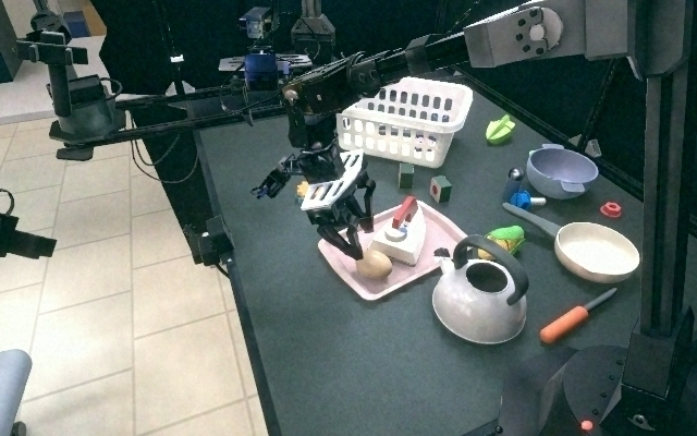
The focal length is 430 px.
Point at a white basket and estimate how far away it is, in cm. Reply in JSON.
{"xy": [365, 120], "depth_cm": 85.4}
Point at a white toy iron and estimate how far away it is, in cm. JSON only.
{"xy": [403, 245], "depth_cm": 66.5}
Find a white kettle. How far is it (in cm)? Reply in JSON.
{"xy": [486, 319], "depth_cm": 53.7}
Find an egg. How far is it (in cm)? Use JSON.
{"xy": [370, 268], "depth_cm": 62.2}
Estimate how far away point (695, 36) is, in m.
0.243
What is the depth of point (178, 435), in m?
1.215
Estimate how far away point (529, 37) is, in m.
0.265
